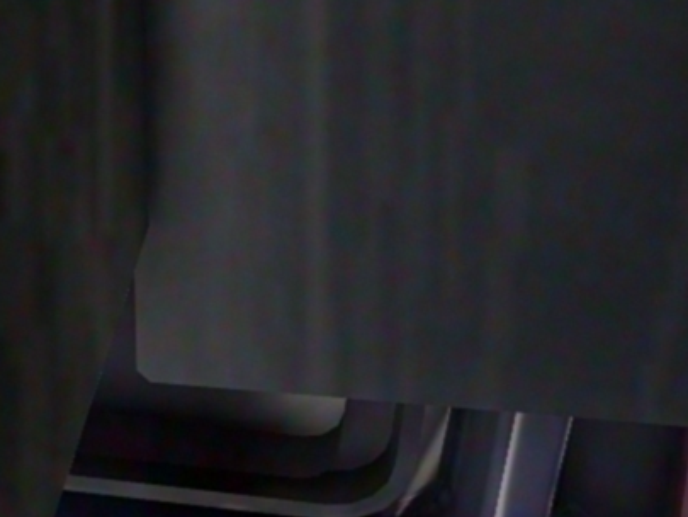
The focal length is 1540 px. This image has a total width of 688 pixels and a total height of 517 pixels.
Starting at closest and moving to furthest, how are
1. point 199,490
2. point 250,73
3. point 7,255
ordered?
point 7,255 → point 250,73 → point 199,490

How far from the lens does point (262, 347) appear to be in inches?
3.13

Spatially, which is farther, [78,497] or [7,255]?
[78,497]

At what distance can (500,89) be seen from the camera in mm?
71

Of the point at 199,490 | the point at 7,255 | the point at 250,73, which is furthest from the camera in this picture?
the point at 199,490

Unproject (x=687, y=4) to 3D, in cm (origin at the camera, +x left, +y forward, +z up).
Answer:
(-1.5, 6.8, 1.1)

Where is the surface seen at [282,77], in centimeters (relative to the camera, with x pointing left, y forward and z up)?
(0.3, 7.1, 0.8)

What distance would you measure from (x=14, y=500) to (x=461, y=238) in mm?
31

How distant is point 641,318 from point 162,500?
0.182 feet

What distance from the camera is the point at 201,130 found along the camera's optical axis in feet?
0.240

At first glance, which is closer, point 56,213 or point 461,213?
point 56,213

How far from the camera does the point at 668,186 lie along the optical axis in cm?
7.3

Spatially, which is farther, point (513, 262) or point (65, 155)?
point (513, 262)

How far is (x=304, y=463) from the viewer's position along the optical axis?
12.0 cm

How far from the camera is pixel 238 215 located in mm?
75

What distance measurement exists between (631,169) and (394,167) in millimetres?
11

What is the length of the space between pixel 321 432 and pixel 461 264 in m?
0.051

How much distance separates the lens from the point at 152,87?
7.2 centimetres

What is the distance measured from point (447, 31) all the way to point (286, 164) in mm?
10

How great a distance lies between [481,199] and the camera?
74mm

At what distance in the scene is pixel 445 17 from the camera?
0.227ft

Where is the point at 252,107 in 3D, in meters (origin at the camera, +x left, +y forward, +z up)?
(0.004, 0.072, 0.007)
